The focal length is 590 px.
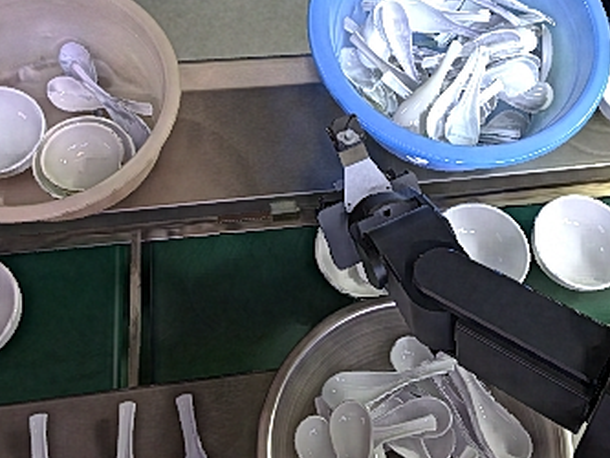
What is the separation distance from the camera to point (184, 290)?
674mm

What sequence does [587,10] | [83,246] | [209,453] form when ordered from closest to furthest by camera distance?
[209,453], [587,10], [83,246]

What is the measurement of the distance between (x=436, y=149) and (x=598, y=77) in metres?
0.202

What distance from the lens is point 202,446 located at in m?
0.568

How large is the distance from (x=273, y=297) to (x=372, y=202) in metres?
0.207

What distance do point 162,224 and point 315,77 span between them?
25.6 cm

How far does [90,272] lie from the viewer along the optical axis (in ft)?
2.252

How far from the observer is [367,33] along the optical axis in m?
0.659

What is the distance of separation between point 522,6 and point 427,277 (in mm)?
434

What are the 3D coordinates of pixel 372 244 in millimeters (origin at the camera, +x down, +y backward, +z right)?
(12, -468, 55)

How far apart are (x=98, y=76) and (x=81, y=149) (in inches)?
4.18

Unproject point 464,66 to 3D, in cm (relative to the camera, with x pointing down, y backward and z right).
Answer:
(-17.3, -61.2, 17.1)

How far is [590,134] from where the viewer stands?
2.300ft

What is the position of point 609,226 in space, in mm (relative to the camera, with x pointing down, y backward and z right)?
(-4, -653, 361)

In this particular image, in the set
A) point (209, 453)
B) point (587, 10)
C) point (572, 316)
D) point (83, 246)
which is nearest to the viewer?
point (572, 316)

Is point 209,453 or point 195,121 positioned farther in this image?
point 195,121

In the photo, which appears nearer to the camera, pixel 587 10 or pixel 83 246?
pixel 587 10

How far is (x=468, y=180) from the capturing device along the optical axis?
26.97 inches

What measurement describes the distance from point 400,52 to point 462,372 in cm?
36.1

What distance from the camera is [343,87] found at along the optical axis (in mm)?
589

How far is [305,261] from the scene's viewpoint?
68.3 cm

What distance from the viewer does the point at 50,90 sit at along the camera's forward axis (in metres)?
0.700

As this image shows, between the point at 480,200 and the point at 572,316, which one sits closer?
the point at 572,316
